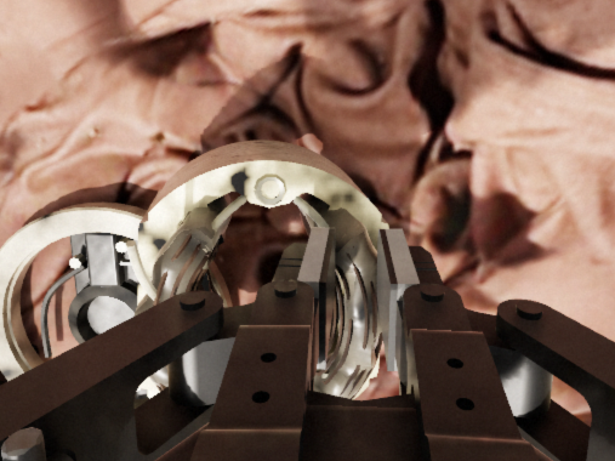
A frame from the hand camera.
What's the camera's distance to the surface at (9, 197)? 24.0 cm.
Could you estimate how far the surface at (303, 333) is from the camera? 9.2 cm.
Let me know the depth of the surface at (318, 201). 17.5 cm.
